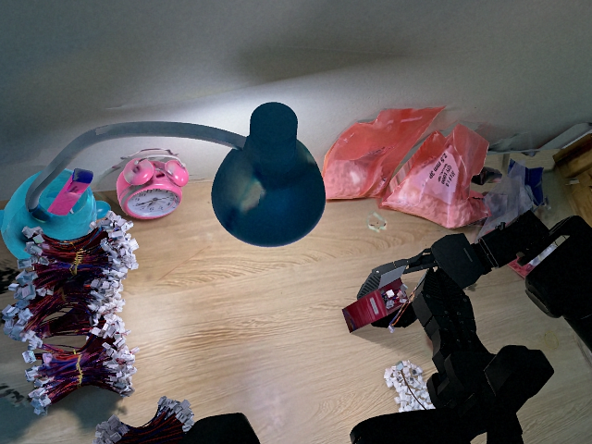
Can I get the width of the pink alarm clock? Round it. Around 9 cm.
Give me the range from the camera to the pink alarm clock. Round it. Around 91 cm.
